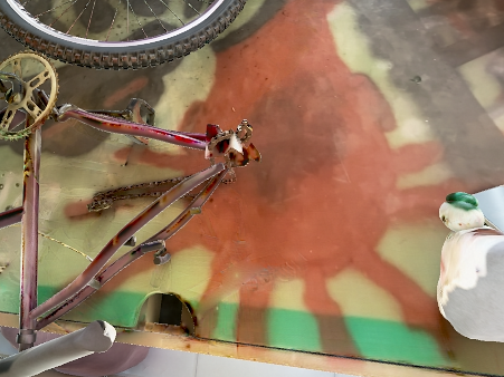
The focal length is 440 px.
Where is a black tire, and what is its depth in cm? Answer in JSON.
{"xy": [24, 27], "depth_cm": 92.4}
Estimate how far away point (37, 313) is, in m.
0.786
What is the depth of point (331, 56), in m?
0.962
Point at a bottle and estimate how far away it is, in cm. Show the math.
Position in the image: (455, 213)
Opposite edges: (457, 191), (464, 229)
Span in pixels = √((464 - 457)² + (229 - 191)²) = 39 px
Real span ≈ 6.0 cm
Distance from the camera = focal length · real span / span in pixels = 440 · 6.0 / 39 = 67.7 cm
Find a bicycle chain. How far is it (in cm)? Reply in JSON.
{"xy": [106, 200], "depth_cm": 94.5}
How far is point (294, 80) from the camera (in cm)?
96.2
